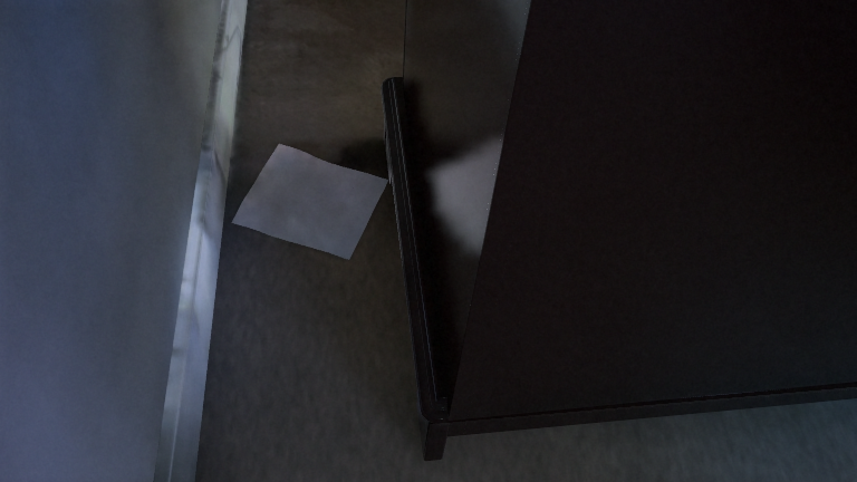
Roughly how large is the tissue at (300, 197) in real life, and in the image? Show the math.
True span ≈ 17.0 cm
Endpoints: (254, 182), (368, 220)
Apparent span = sqrt((368 - 254)^2 + (220 - 182)^2) = 120 px
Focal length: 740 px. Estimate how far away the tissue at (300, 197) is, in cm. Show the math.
Distance = focal length * true span / apparent span = 740 * 17.0 / 120 = 104.8 cm
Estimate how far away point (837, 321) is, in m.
0.643
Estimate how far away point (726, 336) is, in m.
0.640
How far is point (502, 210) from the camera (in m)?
0.459
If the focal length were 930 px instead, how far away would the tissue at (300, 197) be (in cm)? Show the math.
Distance = focal length * true span / apparent span = 930 * 17.0 / 120 = 131.8 cm
